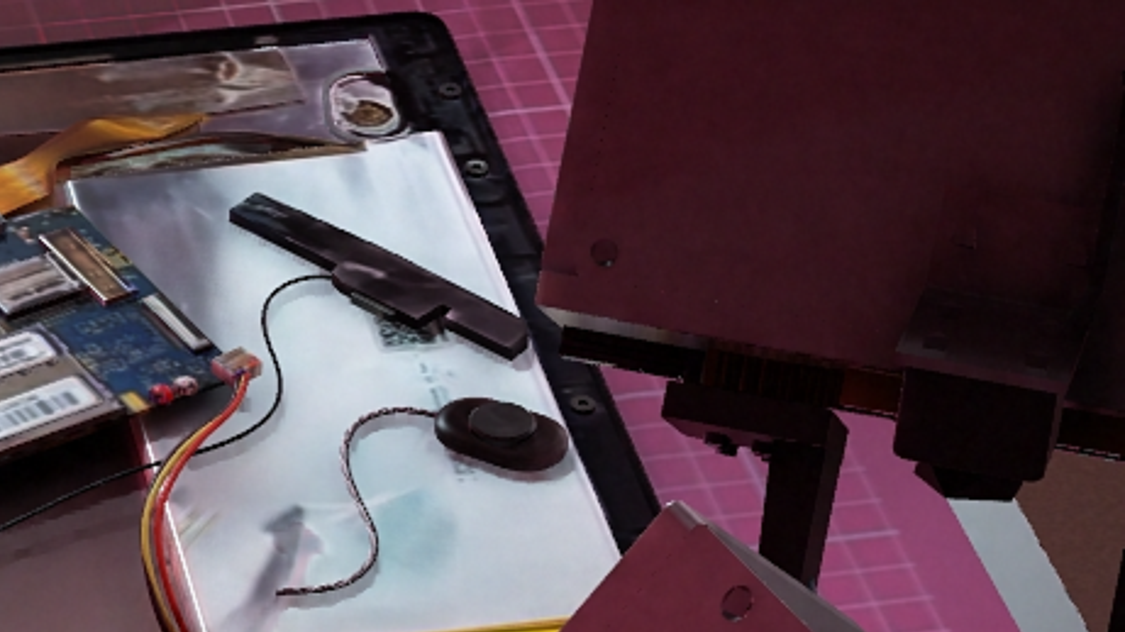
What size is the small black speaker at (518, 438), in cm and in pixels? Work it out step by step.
Real size ≈ 2.6 cm
Opposite edges: (438, 412), (565, 454)
Size in pixels = √((565 − 438)² + (454 − 412)²) = 134 px
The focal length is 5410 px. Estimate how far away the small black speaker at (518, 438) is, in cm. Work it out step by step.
Distance from the camera = focal length × real size ÷ size in pixels = 5410 × 2.6 ÷ 134 = 105.0 cm
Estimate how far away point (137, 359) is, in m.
1.02
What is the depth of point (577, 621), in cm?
66.5
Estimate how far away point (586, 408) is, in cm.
102.1
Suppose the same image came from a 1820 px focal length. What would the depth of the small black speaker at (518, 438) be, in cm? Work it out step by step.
Distance from the camera = focal length × real size ÷ size in pixels = 1820 × 2.6 ÷ 134 = 35.3 cm
